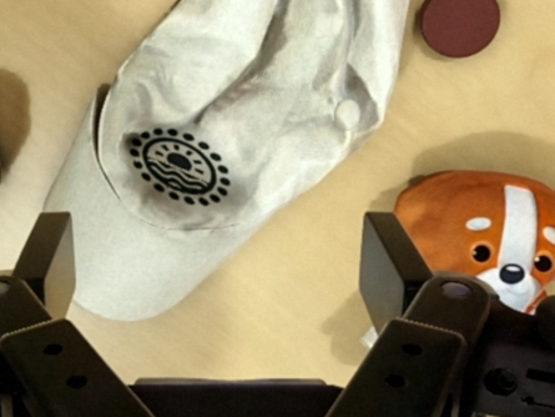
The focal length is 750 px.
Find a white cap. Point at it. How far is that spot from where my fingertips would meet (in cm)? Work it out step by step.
Where the fingertips would meet: at (214, 236), depth ≈ 19.0 cm
White cap: at (286, 59), depth ≈ 39.1 cm
Ahead = object depth − fingertip depth = 39.1 − 19.0 = 20.1 cm
Right of the fingertips ≈ 4.5 cm
Down from the fingertips ≈ -6.8 cm
Total distance = √(ahead² + right² + down²) = √(20.1² + 4.5² + (-6.8)²) = 21.7 cm
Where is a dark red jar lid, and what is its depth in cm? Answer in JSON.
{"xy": [473, 10], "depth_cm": 39.6}
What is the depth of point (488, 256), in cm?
39.3
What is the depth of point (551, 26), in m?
0.405
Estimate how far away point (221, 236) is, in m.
0.407
